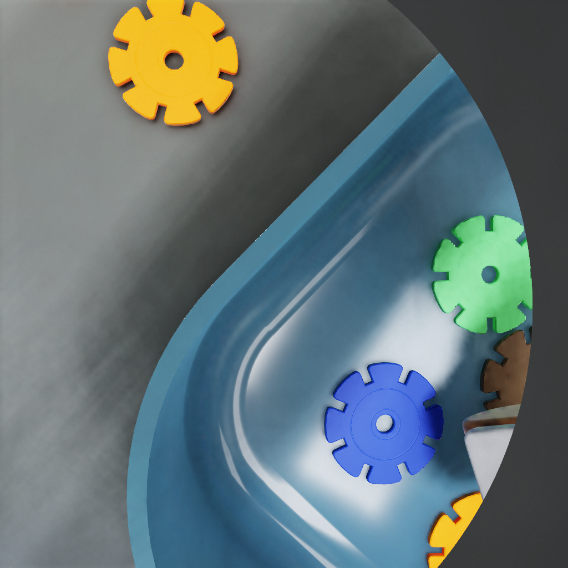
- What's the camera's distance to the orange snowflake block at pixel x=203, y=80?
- 0.149 meters
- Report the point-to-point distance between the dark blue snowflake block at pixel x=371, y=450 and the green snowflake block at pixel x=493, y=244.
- 0.063 meters
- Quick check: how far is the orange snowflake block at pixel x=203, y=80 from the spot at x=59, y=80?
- 0.036 meters
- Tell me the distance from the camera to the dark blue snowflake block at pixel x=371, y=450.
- 0.154 meters
